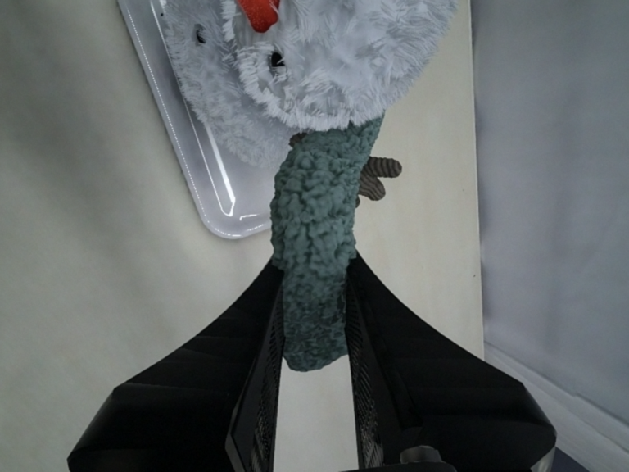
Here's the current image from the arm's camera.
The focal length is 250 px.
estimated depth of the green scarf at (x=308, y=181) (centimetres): 8.7
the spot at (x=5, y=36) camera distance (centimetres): 16.4
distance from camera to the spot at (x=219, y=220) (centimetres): 24.4
